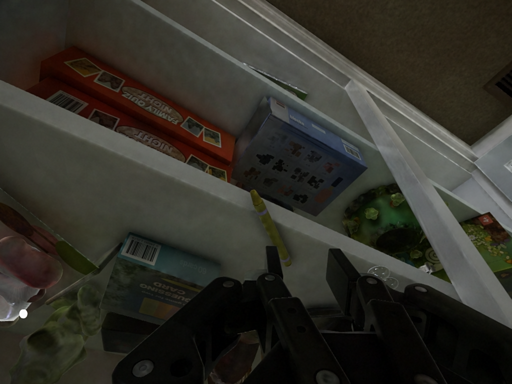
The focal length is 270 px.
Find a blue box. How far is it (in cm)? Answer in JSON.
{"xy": [277, 165], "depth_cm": 45.3}
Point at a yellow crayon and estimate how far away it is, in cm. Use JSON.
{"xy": [263, 214], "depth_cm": 20.0}
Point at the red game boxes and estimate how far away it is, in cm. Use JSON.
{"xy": [151, 113], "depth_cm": 39.8}
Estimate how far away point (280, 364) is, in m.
0.080
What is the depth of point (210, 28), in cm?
63.2
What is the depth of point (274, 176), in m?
0.469
